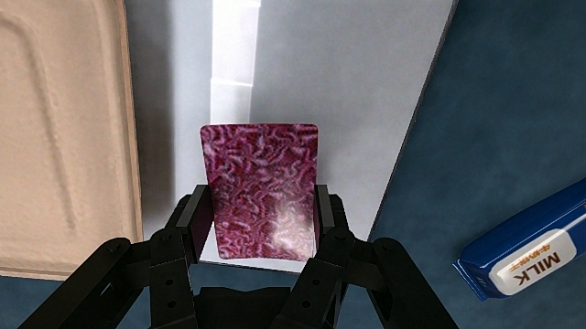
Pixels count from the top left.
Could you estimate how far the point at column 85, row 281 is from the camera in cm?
11.0 cm.

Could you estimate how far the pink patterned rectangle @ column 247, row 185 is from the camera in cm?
17.0 cm.

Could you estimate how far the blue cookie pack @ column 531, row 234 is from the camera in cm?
22.4 cm.

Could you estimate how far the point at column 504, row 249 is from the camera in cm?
22.9 cm.

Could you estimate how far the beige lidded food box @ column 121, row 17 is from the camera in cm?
13.5 cm.

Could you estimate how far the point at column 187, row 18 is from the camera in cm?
17.4 cm.

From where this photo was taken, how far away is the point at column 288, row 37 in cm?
17.8 cm.

